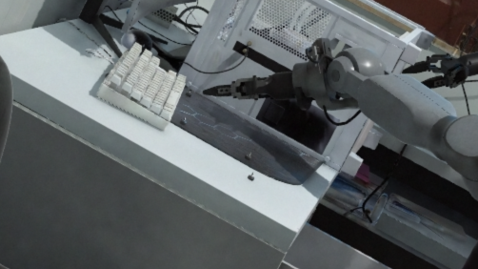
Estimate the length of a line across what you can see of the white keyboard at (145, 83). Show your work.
Actual span ≈ 12.7 cm
Endpoints: (112, 67), (178, 100)
Span in the image = sqrt((178 - 112)^2 + (100 - 67)^2) = 74 px
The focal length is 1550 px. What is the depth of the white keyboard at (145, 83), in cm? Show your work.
Distance = focal length * actual span / span in the image = 1550 * 12.7 / 74 = 266.0 cm
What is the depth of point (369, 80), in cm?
260.7
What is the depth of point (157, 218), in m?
2.366
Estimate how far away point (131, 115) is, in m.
2.514
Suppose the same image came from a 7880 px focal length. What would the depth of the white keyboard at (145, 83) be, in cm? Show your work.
Distance = focal length * actual span / span in the image = 7880 * 12.7 / 74 = 1352.4 cm
